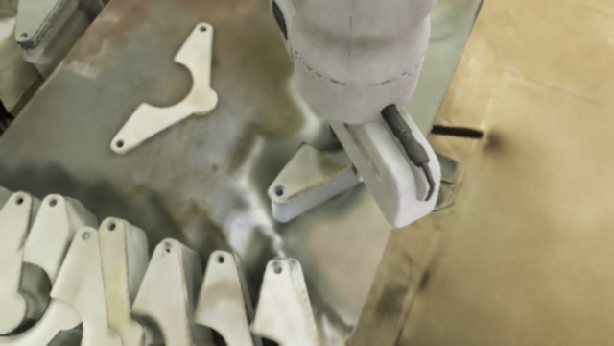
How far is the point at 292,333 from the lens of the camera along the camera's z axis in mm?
414

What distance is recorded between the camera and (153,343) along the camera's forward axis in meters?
0.44

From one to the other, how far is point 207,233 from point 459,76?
1.24m

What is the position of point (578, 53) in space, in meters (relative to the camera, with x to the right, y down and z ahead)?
(0.870, -0.382, 1.566)

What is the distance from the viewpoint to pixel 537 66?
1.55 m

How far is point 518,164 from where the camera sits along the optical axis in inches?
55.75

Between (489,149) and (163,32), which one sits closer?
(163,32)

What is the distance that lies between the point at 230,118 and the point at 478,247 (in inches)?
38.15

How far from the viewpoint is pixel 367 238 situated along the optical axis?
51.0 centimetres

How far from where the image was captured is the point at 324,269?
0.50 meters

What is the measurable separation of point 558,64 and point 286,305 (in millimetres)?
1463

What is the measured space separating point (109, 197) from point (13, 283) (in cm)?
12.9

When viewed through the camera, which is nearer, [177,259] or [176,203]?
[177,259]

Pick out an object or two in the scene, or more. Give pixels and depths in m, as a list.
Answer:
- bracket (316,169): 0.466 m

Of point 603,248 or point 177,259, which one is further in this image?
point 603,248

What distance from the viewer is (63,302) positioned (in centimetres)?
43.0

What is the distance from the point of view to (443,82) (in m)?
0.58

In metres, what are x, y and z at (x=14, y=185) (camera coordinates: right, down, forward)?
(-0.324, 0.014, 0.542)
